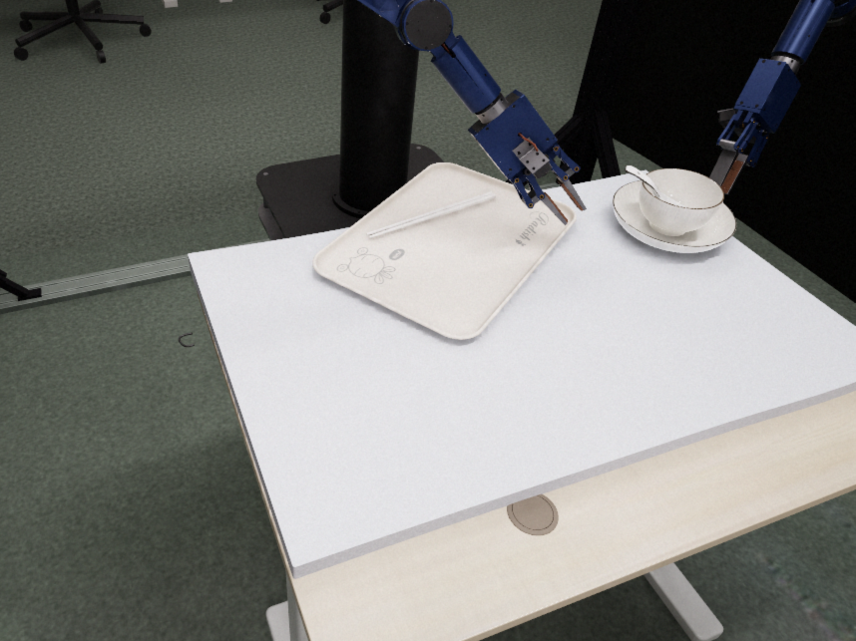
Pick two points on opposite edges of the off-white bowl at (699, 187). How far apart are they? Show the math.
Actual span: about 10.6 cm
Edges: (681, 169), (681, 235)
Apparent span = 235 - 169 = 66 px
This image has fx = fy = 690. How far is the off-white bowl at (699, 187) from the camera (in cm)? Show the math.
Depth = focal length * actual span / apparent span = 690 * 10.6 / 66 = 110.8 cm
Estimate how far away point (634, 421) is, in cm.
79.1
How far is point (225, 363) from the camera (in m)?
0.841
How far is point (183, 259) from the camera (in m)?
2.057
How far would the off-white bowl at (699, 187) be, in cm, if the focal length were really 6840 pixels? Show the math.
Depth = focal length * actual span / apparent span = 6840 * 10.6 / 66 = 1098.5 cm
